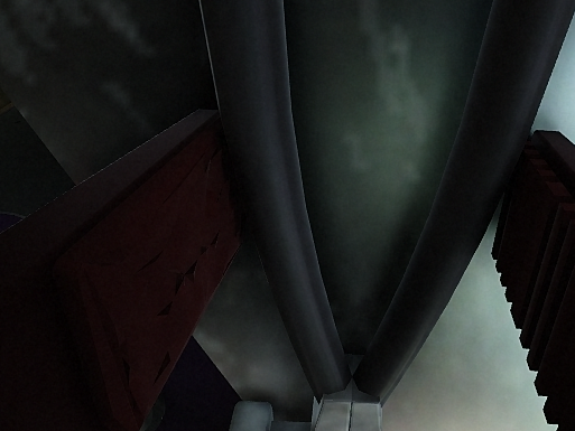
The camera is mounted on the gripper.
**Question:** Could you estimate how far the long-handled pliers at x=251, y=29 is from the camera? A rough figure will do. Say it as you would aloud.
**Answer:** Six centimetres.

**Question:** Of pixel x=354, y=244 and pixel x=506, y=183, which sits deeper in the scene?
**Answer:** Pixel x=354, y=244.

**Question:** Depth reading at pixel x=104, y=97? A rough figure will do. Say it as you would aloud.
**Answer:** Eight centimetres.

